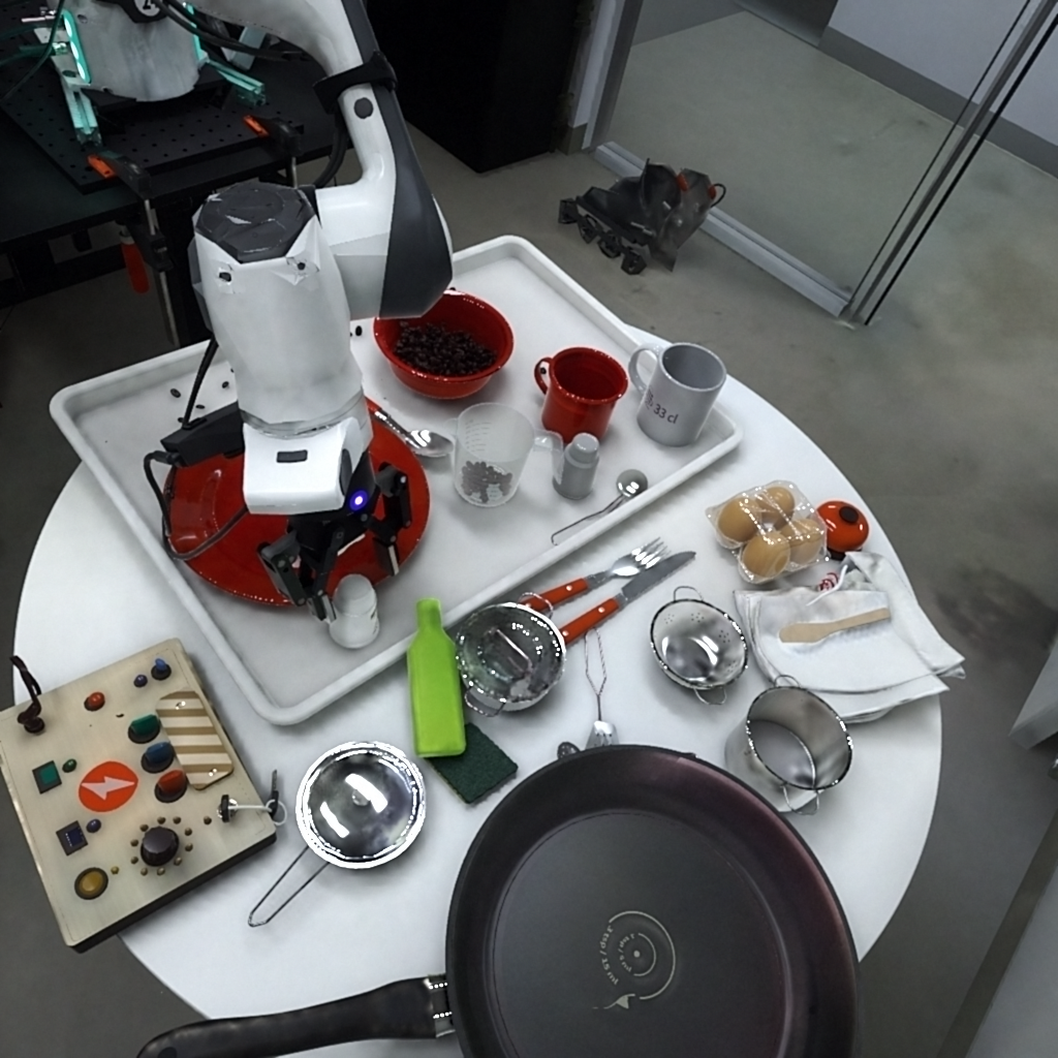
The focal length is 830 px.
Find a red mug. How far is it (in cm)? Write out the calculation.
Position in the image: (574, 407)
Opposite edges: (545, 398), (627, 389)
Apparent size = √((627 - 545)² + (398 - 389)²) = 82 px
Real size ≈ 9.3 cm
Distance from the camera = focal length × real size / apparent size = 830 × 9.3 / 82 = 94.1 cm
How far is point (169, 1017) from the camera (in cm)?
117.5
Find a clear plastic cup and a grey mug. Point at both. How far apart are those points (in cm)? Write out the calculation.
Clear plastic cup: pixel (483, 474), depth ≈ 83.8 cm
Grey mug: pixel (685, 372), depth ≈ 100.2 cm
Difference across the image ≈ 27.1 cm
Depth difference = 100.2 - 83.8 = 16.4 cm
Distance = √(difference across the image² + depth difference²) = √(27.1² + 16.4²) = 31.7 cm
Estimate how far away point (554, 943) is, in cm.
64.3
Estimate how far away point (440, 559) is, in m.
0.841
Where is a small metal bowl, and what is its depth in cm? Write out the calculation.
Position in the image: (688, 649)
Opposite edges: (657, 612), (738, 678)
Apparent size = √((738 - 657)² + (678 - 612)²) = 104 px
Real size ≈ 9.8 cm
Distance from the camera = focal length × real size / apparent size = 830 × 9.8 / 104 = 78.2 cm
